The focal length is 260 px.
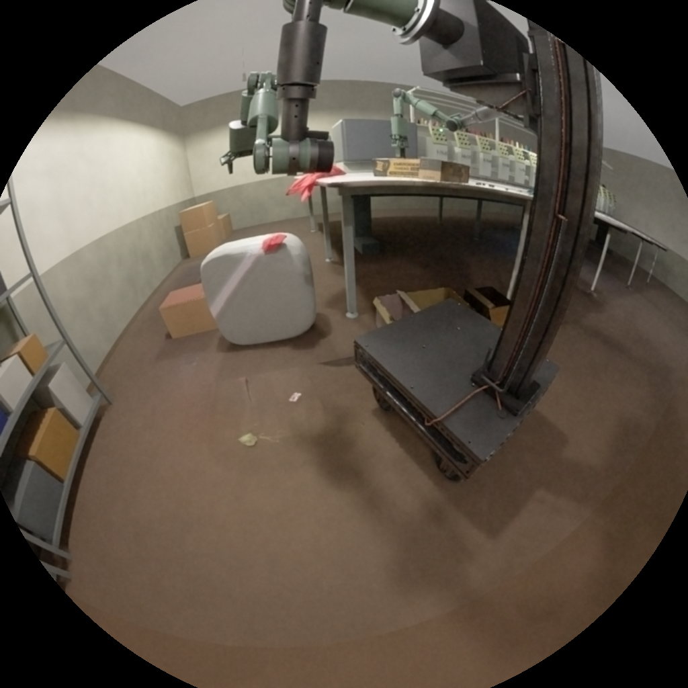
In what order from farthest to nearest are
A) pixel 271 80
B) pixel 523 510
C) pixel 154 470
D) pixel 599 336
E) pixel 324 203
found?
1. pixel 324 203
2. pixel 599 336
3. pixel 154 470
4. pixel 523 510
5. pixel 271 80

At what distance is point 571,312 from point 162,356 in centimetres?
324.5

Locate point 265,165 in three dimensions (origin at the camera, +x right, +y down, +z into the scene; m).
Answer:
(-0.132, -0.300, 0.348)

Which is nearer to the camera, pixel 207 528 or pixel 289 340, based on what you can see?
pixel 207 528

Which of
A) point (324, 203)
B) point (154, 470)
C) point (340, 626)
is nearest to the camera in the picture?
point (340, 626)

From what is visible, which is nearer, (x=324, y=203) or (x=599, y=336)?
(x=599, y=336)

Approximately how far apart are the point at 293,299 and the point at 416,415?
2.830 feet

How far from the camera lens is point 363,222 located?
2643 mm

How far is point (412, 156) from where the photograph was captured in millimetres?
2081

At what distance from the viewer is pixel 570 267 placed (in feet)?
1.21

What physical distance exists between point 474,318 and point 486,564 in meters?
0.92

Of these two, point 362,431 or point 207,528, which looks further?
point 362,431

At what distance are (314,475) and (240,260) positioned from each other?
1000 millimetres

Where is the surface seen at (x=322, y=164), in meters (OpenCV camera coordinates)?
(-0.038, -0.309, 0.367)

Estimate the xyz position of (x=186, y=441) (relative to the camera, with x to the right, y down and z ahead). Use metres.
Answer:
(-0.723, 0.449, 0.971)

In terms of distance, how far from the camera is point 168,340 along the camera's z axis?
1619 mm

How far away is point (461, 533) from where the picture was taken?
634 mm

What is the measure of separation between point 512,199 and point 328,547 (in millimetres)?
1916

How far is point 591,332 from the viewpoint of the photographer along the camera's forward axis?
54.13 inches

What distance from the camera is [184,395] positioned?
1.20 meters

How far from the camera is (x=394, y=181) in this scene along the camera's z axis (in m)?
0.84

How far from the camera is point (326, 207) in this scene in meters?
2.15

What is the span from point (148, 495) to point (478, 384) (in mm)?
1334
